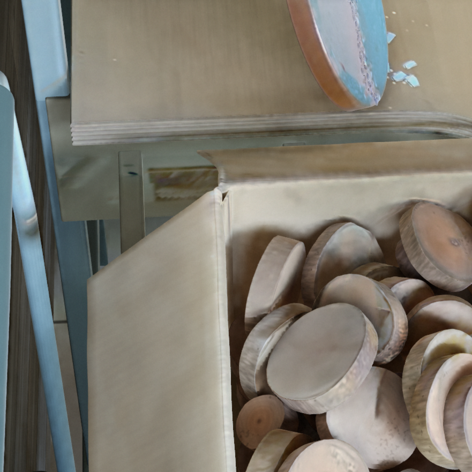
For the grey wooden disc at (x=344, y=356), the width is 0.078 m.
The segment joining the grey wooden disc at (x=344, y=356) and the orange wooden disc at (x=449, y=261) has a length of 0.130 m.
